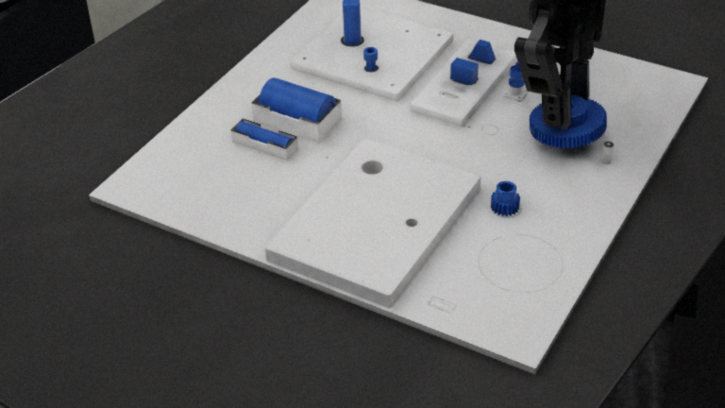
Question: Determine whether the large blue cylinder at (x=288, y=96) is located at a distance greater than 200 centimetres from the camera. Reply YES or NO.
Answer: NO

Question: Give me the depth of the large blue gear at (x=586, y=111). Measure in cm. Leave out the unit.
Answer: 93.3

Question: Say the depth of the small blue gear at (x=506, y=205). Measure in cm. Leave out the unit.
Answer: 88.8

